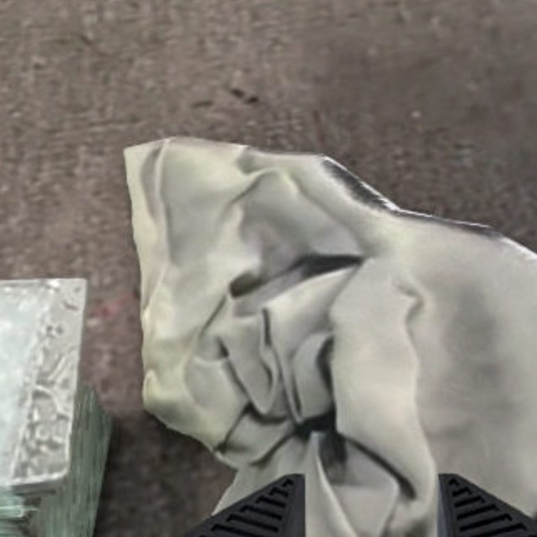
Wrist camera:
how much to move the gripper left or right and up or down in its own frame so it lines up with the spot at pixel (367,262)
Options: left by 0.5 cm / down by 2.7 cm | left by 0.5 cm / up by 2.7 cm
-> left by 0.5 cm / up by 2.7 cm
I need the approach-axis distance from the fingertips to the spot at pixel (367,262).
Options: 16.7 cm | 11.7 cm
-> 16.7 cm
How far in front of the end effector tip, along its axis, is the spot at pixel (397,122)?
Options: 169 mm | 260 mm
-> 260 mm
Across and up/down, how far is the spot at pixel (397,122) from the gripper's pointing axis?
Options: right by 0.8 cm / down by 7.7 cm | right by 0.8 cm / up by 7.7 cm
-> right by 0.8 cm / up by 7.7 cm
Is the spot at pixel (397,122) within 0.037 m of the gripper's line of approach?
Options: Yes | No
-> No
